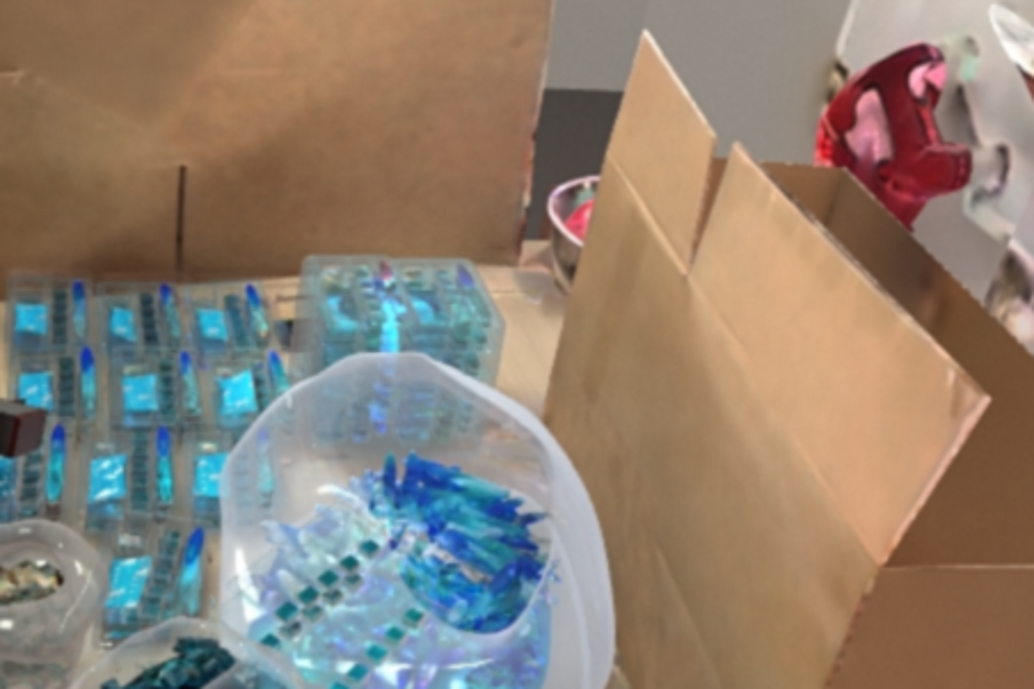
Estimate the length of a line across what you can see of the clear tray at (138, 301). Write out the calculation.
Real size ~ 11.3 cm
Edges: (96, 317), (182, 312)
Size in the image = sqrt((182 - 96)**2 + (317 - 312)**2) = 86 px
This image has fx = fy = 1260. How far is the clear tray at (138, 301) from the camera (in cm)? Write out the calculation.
Depth = focal length * real size / size in the image = 1260 * 11.3 / 86 = 165.6 cm
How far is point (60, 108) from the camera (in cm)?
160.1
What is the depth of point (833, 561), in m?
0.933
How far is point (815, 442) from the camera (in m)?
0.976
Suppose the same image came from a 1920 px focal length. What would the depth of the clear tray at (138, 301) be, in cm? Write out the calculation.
Depth = focal length * real size / size in the image = 1920 * 11.3 / 86 = 252.3 cm
